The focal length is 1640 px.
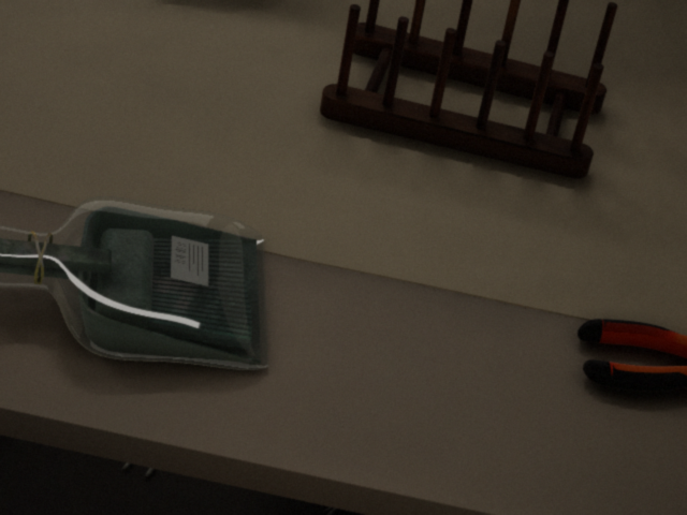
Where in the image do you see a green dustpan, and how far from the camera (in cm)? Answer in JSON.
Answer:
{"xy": [136, 305], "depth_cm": 104.5}

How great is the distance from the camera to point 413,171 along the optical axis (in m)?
1.25

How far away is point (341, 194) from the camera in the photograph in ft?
3.99

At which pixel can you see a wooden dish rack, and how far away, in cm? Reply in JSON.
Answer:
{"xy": [466, 131], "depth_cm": 126.9}

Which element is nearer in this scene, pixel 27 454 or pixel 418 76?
pixel 418 76

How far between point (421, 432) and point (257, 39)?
1.498ft

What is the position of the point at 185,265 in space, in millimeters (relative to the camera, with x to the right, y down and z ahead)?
(-105, 5, 1088)

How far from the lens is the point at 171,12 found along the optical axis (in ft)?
4.53

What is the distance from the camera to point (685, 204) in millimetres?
1266

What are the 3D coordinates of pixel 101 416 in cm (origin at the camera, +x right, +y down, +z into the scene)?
(-14.9, 9.8, 100.9)

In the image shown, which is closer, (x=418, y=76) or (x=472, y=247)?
(x=472, y=247)

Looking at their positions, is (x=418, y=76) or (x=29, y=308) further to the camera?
(x=418, y=76)

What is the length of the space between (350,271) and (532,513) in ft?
0.78

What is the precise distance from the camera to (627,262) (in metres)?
1.20

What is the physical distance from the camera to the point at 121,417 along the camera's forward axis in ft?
3.32

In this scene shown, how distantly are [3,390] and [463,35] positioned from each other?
20.48 inches

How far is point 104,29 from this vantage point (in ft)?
4.41

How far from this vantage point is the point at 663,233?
4.046 ft

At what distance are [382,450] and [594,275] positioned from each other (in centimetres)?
25.0
